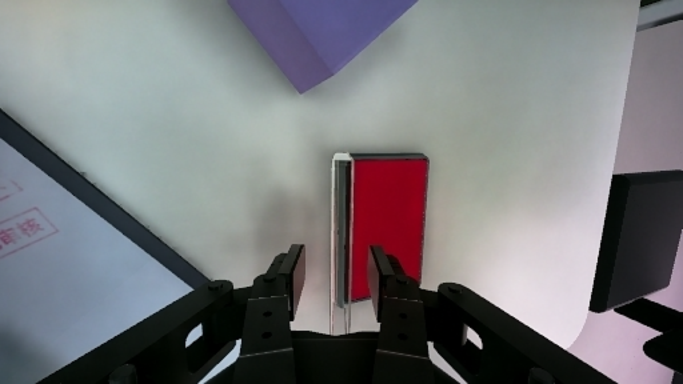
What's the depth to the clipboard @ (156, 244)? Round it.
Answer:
17 cm.
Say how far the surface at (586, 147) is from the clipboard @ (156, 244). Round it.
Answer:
43 cm.
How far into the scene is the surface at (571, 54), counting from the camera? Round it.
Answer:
29 cm.
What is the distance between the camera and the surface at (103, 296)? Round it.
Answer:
17 cm.
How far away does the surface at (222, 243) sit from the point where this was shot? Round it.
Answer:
19 cm.
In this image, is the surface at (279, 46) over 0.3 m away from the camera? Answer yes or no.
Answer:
No.
